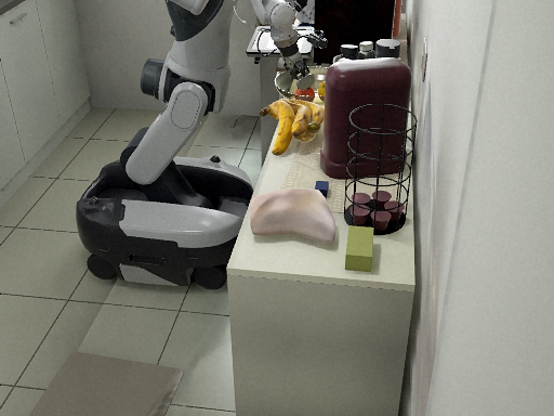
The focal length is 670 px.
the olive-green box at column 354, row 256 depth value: 1.42 metres.
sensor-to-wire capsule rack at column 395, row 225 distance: 1.58 metres.
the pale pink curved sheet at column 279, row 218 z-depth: 1.54 metres.
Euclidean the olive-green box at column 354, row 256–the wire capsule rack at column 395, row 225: 0.20 metres.
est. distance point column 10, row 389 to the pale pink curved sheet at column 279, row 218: 1.41 metres.
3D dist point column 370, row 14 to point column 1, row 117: 1.93 metres.
